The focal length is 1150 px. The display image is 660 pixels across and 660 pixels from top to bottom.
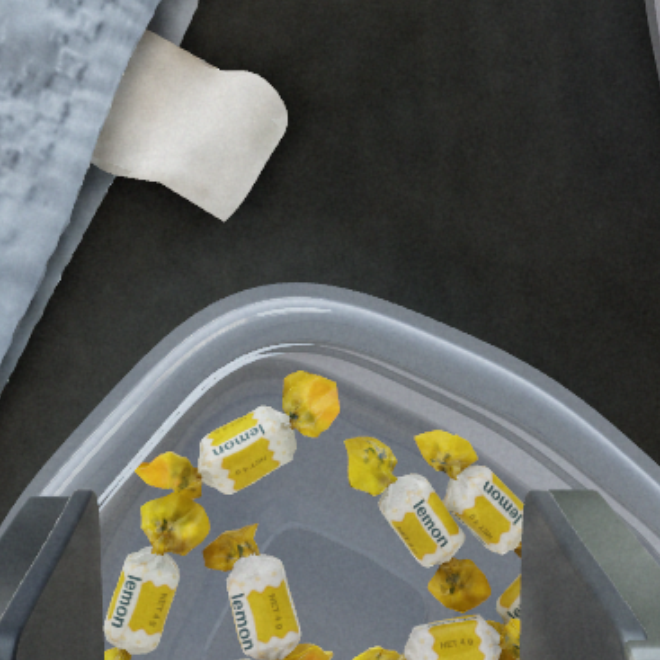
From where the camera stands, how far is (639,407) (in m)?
0.33

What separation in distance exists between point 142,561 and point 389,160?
12.3 cm

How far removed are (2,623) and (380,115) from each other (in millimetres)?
239

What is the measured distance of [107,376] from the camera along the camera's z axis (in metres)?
0.30

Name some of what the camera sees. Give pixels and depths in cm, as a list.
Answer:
- sweet [410,506]: 30.5 cm

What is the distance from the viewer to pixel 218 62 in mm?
296

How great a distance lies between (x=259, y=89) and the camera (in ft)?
0.96

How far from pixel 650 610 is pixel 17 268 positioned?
0.22 metres

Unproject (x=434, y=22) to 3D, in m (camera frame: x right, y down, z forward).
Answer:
(0.028, -0.083, 0.305)

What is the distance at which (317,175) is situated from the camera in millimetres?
304

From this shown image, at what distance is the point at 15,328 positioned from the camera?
286 mm

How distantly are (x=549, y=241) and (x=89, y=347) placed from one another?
0.423ft

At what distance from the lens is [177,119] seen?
29.0 cm

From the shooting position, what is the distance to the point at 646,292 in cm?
32.6

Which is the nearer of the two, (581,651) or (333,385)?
(581,651)

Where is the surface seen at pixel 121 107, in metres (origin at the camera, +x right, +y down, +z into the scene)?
(-0.053, -0.057, 0.286)

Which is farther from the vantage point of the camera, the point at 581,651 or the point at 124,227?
the point at 124,227
